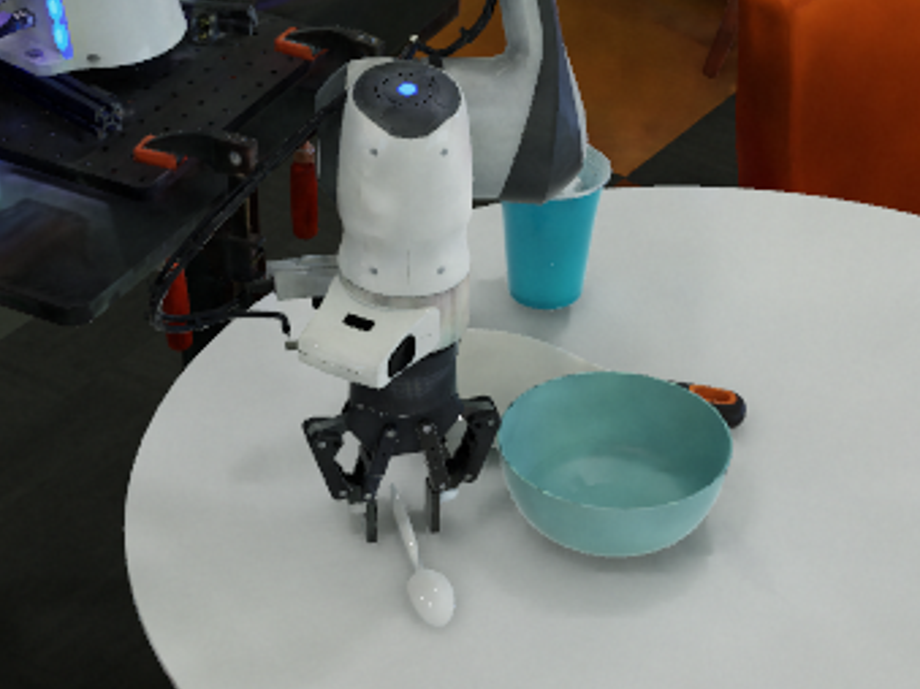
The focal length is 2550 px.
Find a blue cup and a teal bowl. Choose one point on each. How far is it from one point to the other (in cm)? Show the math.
Blue cup: at (538, 250), depth ~ 204.4 cm
Teal bowl: at (554, 438), depth ~ 190.4 cm
Offset in the image plane ~ 15.5 cm
Depth offset = 204.4 - 190.4 = 14.0 cm
Total distance = sqrt(offset in the image plane**2 + depth offset**2) = sqrt(15.5**2 + 14.0**2) = 20.9 cm
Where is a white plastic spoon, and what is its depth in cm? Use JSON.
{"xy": [427, 595], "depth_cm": 176.0}
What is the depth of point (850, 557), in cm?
185.6
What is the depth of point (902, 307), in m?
2.13
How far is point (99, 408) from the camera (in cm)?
318.8
